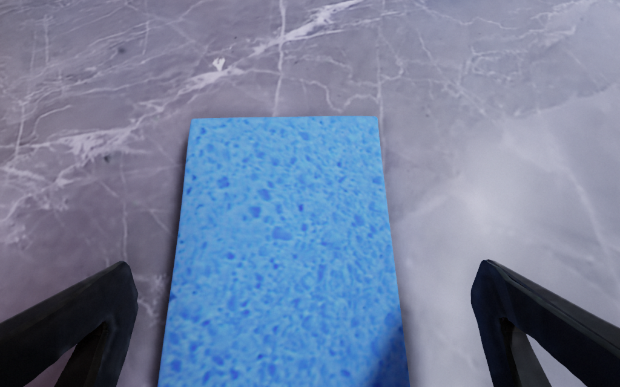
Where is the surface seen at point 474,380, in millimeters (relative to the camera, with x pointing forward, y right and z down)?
(119, 55, 63)

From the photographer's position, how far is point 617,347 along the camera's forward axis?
5.5cm

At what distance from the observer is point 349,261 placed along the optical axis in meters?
0.121

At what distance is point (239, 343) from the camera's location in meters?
0.110

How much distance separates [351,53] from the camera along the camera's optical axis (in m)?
0.175

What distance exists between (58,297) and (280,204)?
0.071 meters

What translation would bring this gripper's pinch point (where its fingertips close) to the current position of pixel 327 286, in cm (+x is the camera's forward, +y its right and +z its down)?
(2.0, 0.7, 0.7)

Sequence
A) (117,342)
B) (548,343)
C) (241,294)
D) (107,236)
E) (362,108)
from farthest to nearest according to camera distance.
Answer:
(362,108) → (107,236) → (241,294) → (117,342) → (548,343)

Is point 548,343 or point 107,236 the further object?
point 107,236

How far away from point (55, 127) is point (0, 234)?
5.0cm

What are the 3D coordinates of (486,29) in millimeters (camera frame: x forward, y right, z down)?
(182, 90, -84)

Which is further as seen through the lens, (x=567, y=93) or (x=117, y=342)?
(x=567, y=93)

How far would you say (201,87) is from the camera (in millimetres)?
167

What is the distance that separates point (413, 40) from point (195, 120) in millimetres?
115

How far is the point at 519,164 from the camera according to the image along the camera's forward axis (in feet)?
0.496

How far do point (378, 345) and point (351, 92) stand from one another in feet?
0.359

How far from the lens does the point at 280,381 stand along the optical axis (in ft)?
0.349

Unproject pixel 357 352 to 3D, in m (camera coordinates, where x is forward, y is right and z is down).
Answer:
(0.109, 0.015, 0.049)

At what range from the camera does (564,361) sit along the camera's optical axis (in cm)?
6.3

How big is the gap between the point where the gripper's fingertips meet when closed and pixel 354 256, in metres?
0.029

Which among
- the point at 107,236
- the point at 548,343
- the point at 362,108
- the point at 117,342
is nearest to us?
the point at 548,343

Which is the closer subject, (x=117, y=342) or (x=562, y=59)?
(x=117, y=342)

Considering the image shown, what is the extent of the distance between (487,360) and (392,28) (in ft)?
0.514

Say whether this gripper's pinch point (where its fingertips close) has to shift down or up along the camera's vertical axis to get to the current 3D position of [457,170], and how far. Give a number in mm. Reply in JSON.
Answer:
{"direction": "up", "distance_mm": 34}

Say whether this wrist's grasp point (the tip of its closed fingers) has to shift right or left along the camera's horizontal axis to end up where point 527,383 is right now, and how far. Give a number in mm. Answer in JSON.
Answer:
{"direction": "right", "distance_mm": 50}

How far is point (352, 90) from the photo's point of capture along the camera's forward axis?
16.6 cm

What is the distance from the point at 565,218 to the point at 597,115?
0.057 meters
